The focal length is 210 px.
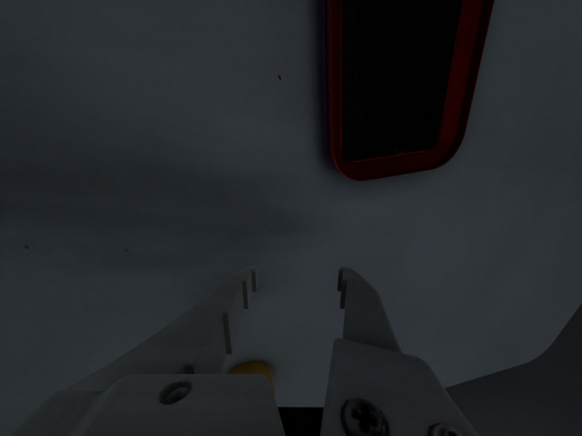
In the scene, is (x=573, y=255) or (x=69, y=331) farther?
(x=573, y=255)

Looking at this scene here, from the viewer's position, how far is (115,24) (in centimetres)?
8.7

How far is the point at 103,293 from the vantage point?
127 millimetres

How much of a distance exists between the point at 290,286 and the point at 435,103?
0.153 metres

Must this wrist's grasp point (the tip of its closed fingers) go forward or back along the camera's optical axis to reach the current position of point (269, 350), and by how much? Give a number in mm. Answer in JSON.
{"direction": "forward", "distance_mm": 78}

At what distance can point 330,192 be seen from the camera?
0.142 meters

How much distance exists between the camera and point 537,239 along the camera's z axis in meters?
0.227

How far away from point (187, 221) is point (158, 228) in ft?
0.053

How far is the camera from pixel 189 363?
0.046 metres

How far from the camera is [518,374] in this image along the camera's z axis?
15.22 inches

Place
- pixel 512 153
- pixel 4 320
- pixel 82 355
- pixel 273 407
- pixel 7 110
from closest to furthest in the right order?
1. pixel 273 407
2. pixel 7 110
3. pixel 4 320
4. pixel 82 355
5. pixel 512 153

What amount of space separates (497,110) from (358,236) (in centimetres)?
13.3

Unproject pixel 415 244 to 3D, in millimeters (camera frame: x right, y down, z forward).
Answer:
(106, 23, 181)

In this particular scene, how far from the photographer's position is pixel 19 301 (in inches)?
4.61

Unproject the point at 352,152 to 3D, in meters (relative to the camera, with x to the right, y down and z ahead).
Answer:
(0.036, -0.038, 0.125)

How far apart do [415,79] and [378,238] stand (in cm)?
10.6

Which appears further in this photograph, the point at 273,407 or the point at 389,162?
the point at 389,162

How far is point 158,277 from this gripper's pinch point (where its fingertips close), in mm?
86

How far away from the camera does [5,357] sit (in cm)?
12.7

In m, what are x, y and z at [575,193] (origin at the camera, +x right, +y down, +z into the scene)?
(0.285, -0.025, 0.213)

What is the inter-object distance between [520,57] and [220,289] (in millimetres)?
231

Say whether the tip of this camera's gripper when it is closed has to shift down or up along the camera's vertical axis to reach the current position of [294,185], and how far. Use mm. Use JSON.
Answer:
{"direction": "up", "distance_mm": 46}

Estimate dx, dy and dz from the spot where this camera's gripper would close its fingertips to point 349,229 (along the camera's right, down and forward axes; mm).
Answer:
(45, -17, 52)

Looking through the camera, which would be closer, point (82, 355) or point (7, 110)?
point (7, 110)

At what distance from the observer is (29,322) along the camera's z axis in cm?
12.3

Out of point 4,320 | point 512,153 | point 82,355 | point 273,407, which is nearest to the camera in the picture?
point 273,407

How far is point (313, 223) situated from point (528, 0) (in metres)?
0.188
